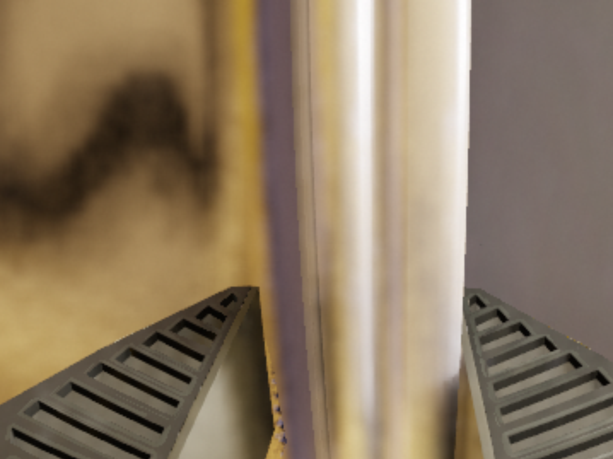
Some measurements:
> Which is closest to the camera between the surface at 359,113 and the surface at 7,236? Reply in plain English.
The nearer one is the surface at 359,113.
> Is the surface at 250,94 or the surface at 487,301 the nearer one? Reply in plain English.
Pretty sure it's the surface at 487,301.
> How much distance separates the camera from the surface at 340,202? Reply in plain English.
Roughly 2.5 inches from the viewpoint.
> What's the camera depth reading for the surface at 45,280? Reply in plain English.
About 4.8 inches.
> What's the depth to the surface at 255,340? Reply in plain English.
The surface at 255,340 sits about 3.6 inches away.
> What's the straight distance from the surface at 487,301 over to the surface at 340,202? Reply in plain English.
I get 1.3 inches.
> What is the Euclidean distance between the surface at 250,94 and the surface at 45,280? Reply in plain English.
2.3 inches
